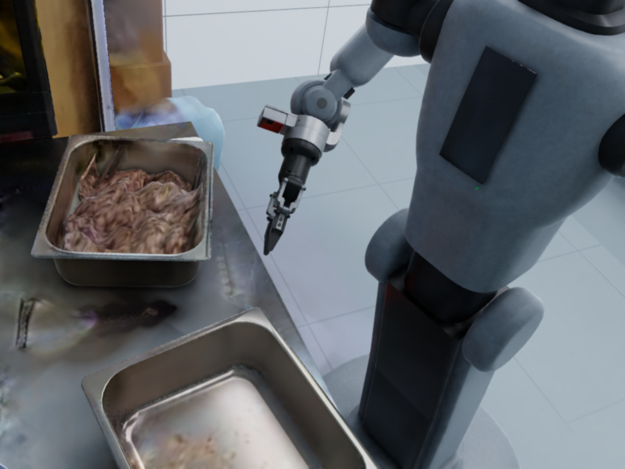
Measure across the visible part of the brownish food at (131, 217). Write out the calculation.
Physical size: about 11.9 cm
Endpoints: (105, 219), (174, 215)
Apparent size = sqrt((174 - 105)^2 + (219 - 215)^2) = 69 px
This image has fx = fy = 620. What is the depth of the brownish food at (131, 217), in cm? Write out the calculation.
Depth = focal length * physical size / apparent size = 620 * 11.9 / 69 = 106.9 cm
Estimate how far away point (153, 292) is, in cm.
103.3
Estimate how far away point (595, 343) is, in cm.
215.5
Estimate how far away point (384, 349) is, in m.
1.155
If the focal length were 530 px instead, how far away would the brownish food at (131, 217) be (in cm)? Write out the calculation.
Depth = focal length * physical size / apparent size = 530 * 11.9 / 69 = 91.4 cm
